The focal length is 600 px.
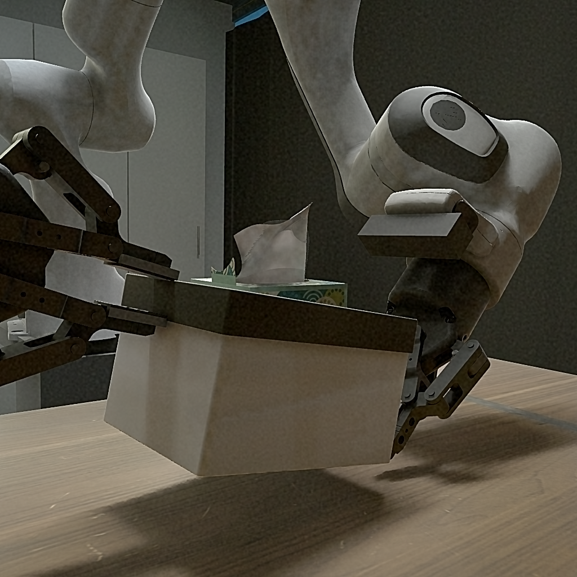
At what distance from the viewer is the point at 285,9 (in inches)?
23.45

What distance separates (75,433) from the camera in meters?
0.51

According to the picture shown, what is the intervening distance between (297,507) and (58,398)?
0.55 m

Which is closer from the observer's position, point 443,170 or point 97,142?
point 443,170

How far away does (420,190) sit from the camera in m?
0.49

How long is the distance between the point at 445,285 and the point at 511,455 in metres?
0.15

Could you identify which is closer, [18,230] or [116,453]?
[18,230]

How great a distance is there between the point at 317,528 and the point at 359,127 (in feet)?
1.43

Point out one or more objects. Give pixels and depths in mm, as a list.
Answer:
- black box lid (266, 313): 314 mm

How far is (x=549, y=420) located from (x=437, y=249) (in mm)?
238

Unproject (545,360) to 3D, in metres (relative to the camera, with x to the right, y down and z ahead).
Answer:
(0.858, 0.240, 2.003)

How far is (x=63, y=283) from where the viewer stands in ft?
2.76

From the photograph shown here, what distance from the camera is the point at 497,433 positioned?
537 millimetres

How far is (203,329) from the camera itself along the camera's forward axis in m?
0.31

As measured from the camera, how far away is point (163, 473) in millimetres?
432

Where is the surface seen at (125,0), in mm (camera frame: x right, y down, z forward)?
(-203, -358, 745)

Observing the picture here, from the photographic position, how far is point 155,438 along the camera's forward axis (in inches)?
13.05
